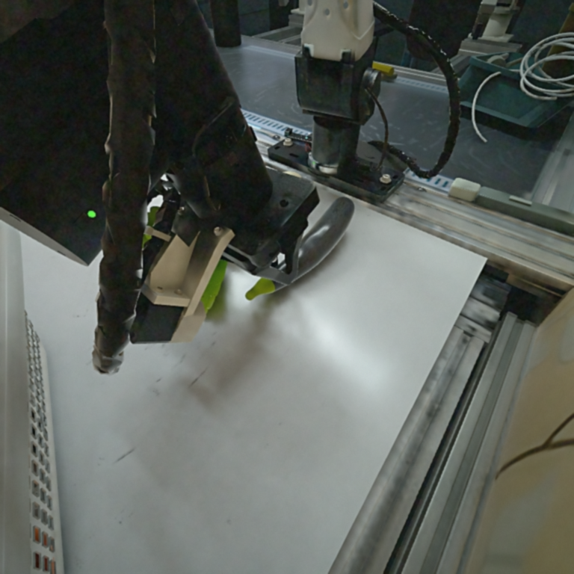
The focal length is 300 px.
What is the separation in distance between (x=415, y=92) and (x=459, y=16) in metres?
1.168

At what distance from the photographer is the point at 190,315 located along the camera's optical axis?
0.202 m

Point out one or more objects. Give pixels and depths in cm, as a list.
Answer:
- flask (226, 13): 82.9 cm
- dark curved rod (328, 227): 30.1 cm

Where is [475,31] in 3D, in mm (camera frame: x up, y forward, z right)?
(575, 673, 425)

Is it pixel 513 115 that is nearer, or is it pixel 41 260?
pixel 41 260

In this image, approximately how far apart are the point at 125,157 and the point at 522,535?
260 millimetres

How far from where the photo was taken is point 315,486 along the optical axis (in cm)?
19.4

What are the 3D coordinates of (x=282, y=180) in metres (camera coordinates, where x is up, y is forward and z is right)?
(0.072, 0.203, -0.003)

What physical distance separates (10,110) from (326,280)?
25.5 centimetres

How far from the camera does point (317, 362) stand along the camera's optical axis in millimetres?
250

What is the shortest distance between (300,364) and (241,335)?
5.8cm

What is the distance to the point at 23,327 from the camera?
0.153 meters

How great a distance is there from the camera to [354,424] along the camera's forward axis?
0.219 m

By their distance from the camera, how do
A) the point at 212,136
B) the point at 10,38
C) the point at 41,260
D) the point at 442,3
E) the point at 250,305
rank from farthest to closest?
the point at 442,3 → the point at 41,260 → the point at 250,305 → the point at 212,136 → the point at 10,38

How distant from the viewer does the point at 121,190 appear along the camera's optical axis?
2.48 inches

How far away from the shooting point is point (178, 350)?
257 millimetres

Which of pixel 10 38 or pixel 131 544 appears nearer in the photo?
pixel 10 38

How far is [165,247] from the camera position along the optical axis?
18.3cm
